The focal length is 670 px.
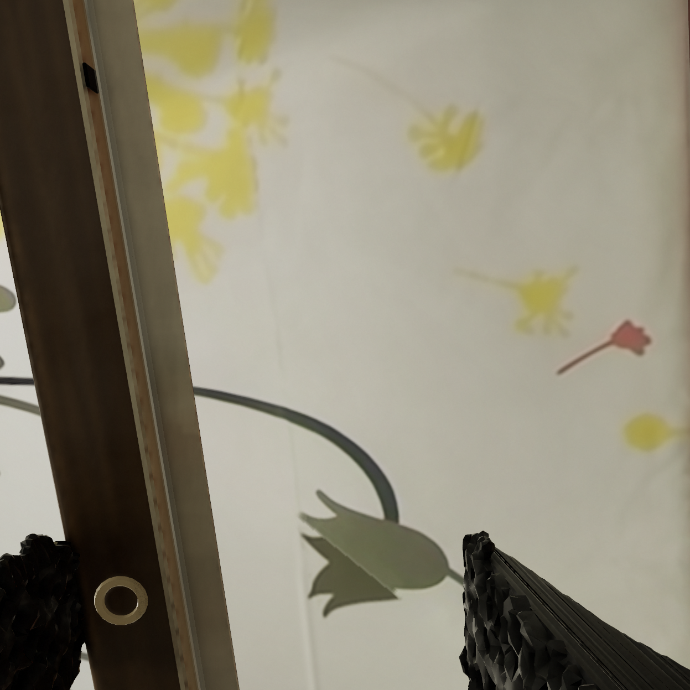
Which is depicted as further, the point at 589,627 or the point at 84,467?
the point at 84,467

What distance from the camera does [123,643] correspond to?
100mm

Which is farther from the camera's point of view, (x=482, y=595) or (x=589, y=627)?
(x=482, y=595)

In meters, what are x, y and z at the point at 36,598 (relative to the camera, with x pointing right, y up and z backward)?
(-0.039, -0.032, -0.085)

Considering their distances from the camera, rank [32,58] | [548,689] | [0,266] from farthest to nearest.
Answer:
[0,266] > [32,58] > [548,689]

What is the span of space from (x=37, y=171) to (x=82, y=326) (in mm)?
21

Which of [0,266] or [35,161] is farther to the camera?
[0,266]

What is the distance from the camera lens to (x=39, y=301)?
91 millimetres

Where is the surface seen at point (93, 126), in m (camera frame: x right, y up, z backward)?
(-0.033, 0.028, -0.088)

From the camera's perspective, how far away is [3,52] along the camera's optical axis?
3.36 inches

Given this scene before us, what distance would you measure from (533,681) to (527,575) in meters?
0.02

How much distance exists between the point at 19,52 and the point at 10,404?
431mm

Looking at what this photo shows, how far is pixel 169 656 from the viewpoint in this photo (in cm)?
10.1

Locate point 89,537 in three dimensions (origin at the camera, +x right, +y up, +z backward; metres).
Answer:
(-0.037, -0.028, -0.097)

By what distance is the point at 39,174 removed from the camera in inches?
3.47

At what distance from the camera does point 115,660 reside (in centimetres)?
10.0

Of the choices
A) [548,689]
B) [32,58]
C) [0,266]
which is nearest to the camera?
[548,689]

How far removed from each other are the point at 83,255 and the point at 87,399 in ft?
0.07

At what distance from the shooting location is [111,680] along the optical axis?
10.1cm

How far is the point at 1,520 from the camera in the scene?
1.580 ft

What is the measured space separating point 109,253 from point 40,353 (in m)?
0.02

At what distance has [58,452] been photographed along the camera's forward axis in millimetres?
94

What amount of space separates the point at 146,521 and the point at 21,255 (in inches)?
1.60
